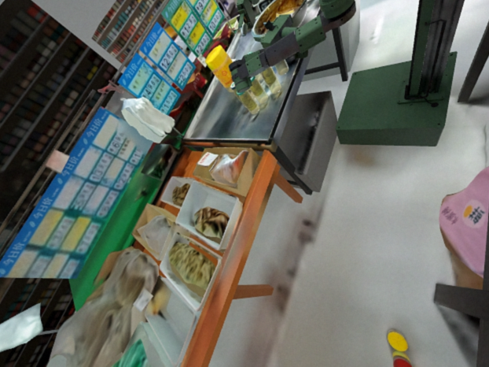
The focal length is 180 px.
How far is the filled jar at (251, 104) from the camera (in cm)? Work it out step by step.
Actual size ≈ 13.8 cm
Opposite edges: (243, 93), (257, 112)
Apparent size = √((257 − 243)² + (112 − 93)²) = 24 px
Distance from the camera = focal length × actual size ÷ apparent size = 180 × 13.8 ÷ 24 = 103.5 cm
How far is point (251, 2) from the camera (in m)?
1.09
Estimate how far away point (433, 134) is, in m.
1.00
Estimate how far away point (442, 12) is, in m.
0.73
